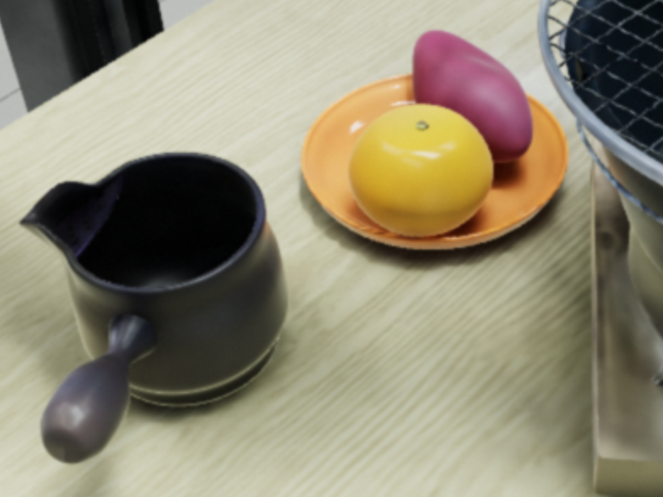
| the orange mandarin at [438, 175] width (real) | 2.9 inches |
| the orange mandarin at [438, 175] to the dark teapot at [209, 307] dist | 5.8 inches |
